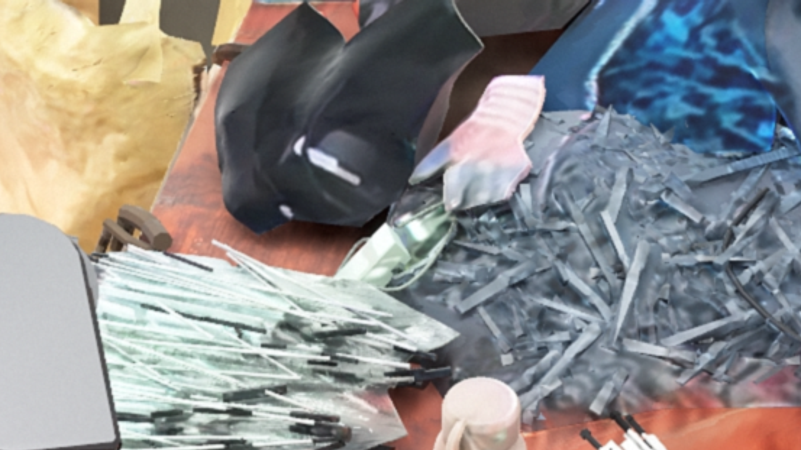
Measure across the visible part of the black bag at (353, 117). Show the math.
True size ≈ 20.0 cm
Edge pixels: (214, 117), (444, 117)
Size in pixels = 444 − 214 = 230 px
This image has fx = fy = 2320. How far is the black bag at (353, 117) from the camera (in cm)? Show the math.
Depth = focal length × true size ÷ size in pixels = 2320 × 20.0 ÷ 230 = 201.7 cm
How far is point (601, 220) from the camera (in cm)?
192.4
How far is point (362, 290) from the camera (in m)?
1.873
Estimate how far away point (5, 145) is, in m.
2.477
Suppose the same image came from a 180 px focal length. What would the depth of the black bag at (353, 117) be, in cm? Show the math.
Depth = focal length × true size ÷ size in pixels = 180 × 20.0 ÷ 230 = 15.7 cm
